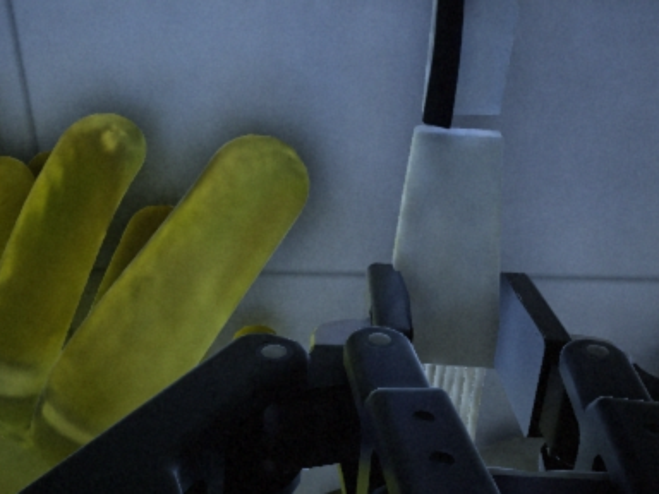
3D distance between the surface at x=323, y=385 and the surface at x=512, y=184 (centimeters):
10
3D distance between the surface at x=112, y=484 and the surface at x=45, y=379 (centimeters):
11
3D distance between the surface at x=115, y=78 and the surface at x=459, y=369 (centimeters):
12
the surface at x=112, y=484 distance to camera (centimeters):
8
distant one of the surface at x=115, y=78, the surface at x=565, y=479:
surface at x=115, y=78
more remote of the surface at x=512, y=184 and the surface at x=459, y=369:
surface at x=512, y=184
